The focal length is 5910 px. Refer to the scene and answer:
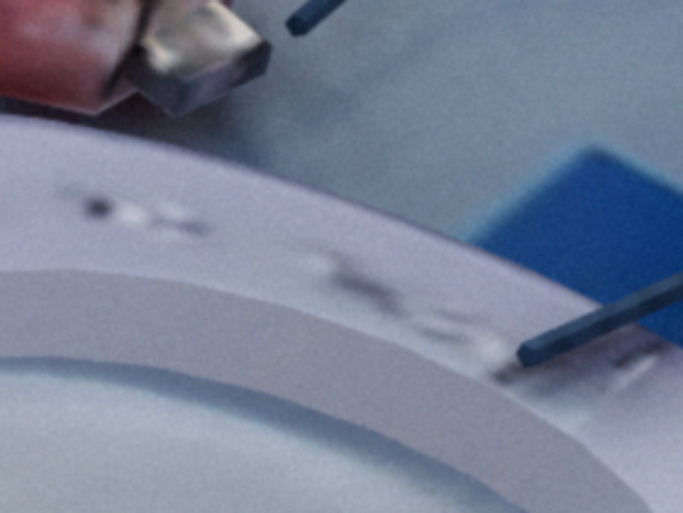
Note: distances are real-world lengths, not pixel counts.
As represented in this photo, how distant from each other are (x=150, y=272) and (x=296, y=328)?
13 mm

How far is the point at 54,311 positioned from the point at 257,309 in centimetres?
1.6

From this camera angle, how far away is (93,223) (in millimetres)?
473

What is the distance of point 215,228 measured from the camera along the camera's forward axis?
18.78 inches

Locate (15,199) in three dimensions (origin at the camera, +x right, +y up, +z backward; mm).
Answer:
(-26, 5, -474)

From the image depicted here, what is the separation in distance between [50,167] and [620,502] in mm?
55

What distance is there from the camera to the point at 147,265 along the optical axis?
1.543 feet

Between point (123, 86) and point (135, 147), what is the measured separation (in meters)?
0.017

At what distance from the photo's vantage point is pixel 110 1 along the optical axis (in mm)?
495

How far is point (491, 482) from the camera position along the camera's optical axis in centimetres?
47.2

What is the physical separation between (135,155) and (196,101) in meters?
0.016

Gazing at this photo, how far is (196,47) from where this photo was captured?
19.66 inches

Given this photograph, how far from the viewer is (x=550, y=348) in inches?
18.48

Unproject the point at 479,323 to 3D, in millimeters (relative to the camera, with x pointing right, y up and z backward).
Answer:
(11, -5, -475)

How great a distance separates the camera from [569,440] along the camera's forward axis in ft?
1.527

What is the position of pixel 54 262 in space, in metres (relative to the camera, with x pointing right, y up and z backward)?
(-0.023, 0.000, -0.468)

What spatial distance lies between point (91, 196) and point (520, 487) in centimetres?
4.2

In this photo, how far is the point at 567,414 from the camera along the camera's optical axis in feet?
1.534
